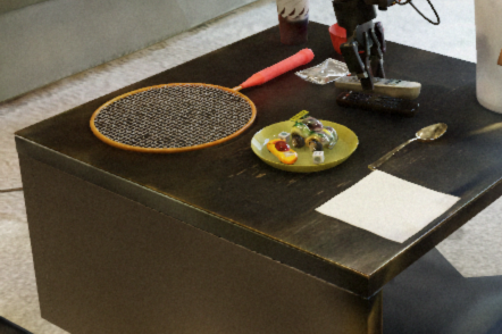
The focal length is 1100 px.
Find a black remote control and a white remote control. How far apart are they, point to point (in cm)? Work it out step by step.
Black remote control: at (384, 102), depth ~ 206.3 cm
White remote control: at (410, 88), depth ~ 200.1 cm
Offset across the image ~ 5.3 cm
Depth offset = 206.3 - 200.1 = 6.2 cm
Distance = sqrt(offset across the image**2 + depth offset**2) = sqrt(5.3**2 + 6.2**2) = 8.2 cm
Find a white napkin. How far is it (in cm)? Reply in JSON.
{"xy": [368, 209], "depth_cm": 172.6}
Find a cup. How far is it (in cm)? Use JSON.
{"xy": [295, 3], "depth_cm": 234.3}
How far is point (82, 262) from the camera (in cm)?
199.0
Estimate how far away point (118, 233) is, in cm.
188.9
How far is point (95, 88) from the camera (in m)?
3.18
